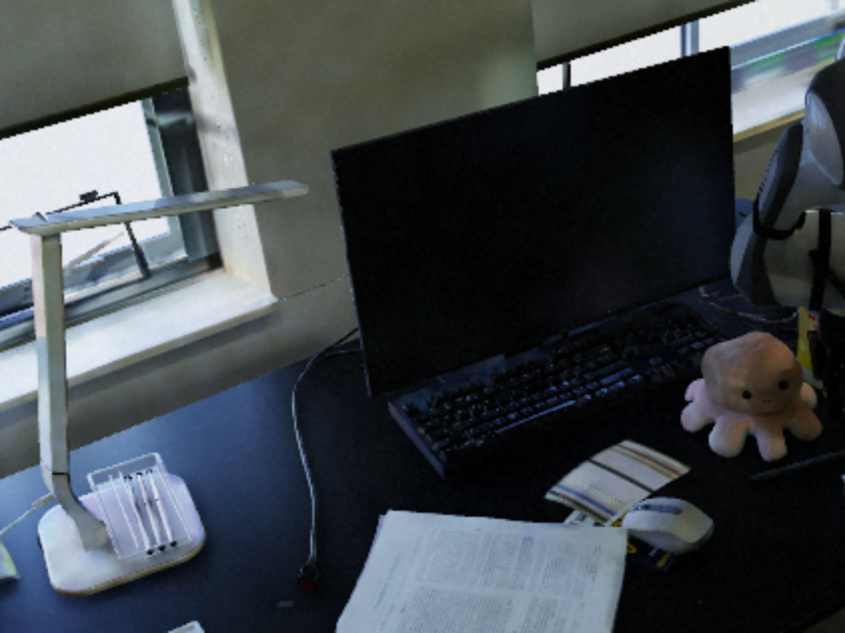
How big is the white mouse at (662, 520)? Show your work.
True size ≈ 9.3 cm
Edge pixels: (632, 507), (706, 540)
Size in the image = √((706 − 632)² + (540 − 507)²) = 81 px
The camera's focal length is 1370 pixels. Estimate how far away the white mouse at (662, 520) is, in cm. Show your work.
Distance = focal length × true size / size in the image = 1370 × 9.3 / 81 = 157.3 cm
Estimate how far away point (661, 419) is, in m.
1.70
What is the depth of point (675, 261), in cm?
177.1
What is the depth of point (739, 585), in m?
1.42
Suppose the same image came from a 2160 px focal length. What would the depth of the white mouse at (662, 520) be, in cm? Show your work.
Distance = focal length × true size / size in the image = 2160 × 9.3 / 81 = 248.0 cm
